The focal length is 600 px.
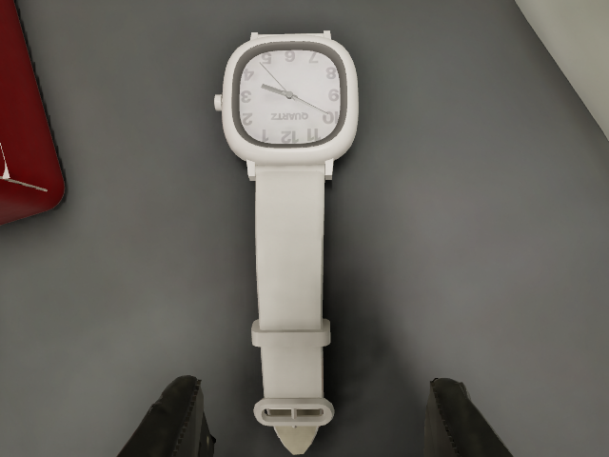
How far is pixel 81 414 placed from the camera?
0.521 feet

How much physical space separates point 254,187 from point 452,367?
71 mm

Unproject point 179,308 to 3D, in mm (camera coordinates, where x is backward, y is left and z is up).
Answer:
(-160, 33, -21)

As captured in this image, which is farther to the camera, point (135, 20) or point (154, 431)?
point (135, 20)

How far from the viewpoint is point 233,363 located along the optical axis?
15.9 cm

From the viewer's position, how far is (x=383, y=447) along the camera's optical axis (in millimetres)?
156

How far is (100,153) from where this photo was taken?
16.3cm

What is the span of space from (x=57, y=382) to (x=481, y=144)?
0.427 ft

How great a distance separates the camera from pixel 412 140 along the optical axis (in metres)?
0.161

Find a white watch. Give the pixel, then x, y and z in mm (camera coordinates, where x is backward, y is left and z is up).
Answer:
(305, 108), at (-145, 0, 29)

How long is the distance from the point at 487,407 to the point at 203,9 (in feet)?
0.432

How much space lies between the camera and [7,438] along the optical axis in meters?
0.159

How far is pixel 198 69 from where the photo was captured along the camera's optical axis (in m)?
0.164

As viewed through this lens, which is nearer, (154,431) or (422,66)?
(154,431)

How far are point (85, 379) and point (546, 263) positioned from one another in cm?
12.6

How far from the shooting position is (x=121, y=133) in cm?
16.3

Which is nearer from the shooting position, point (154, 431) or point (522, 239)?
point (154, 431)

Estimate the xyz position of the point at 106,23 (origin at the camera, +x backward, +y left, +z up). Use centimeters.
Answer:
(-16.6, 5.5, 5.7)
